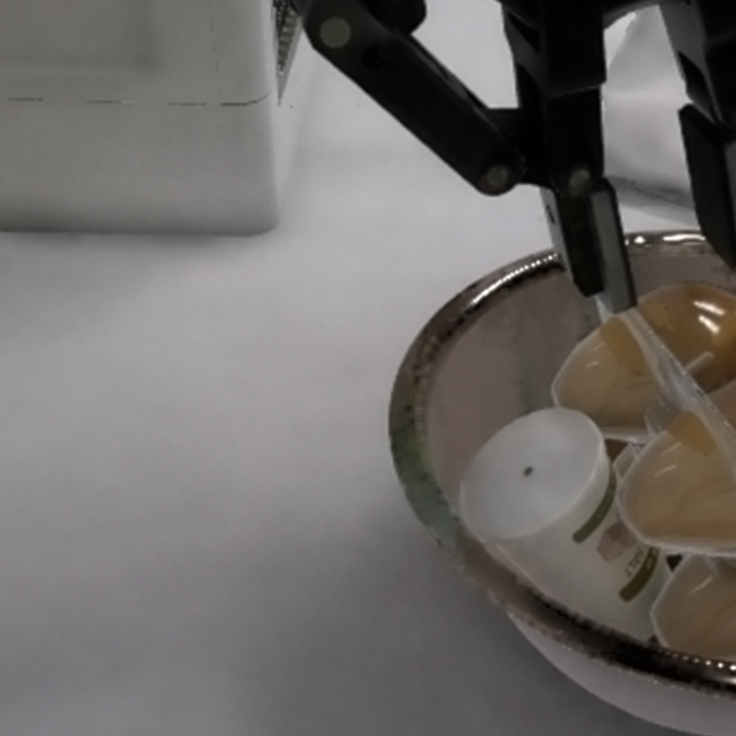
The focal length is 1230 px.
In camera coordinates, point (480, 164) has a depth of 251 millimeters.
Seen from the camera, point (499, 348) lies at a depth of 396 millimeters.
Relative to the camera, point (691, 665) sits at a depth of 269 millimeters.
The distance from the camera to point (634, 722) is 350 millimeters.
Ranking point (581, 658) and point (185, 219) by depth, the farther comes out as point (185, 219).
